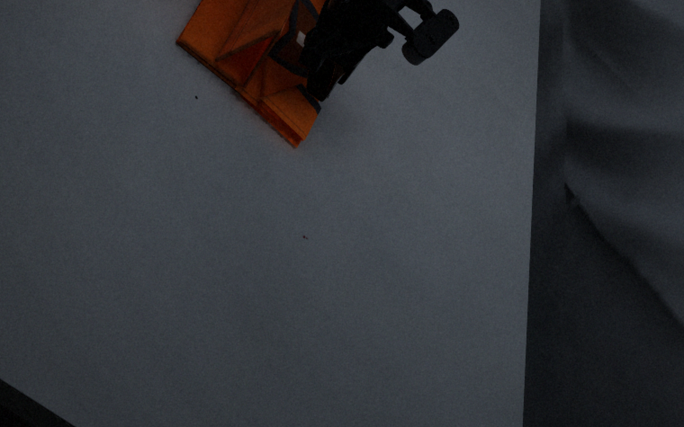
estimated 3D distance, the spot at <353, 223> to the spot at <440, 209> (m)	0.16
estimated 3D distance, the spot at <211, 8> to the spot at <453, 224> (m)	0.36
estimated 3D distance, the spot at <167, 82> to the spot at <509, 334> (m)	0.46
the spot at <453, 224> camera range (m)	1.07
the spot at <440, 209> or the spot at <167, 82> in front	spot at <167, 82>
the spot at <218, 224> distance from viewpoint (m)	0.80
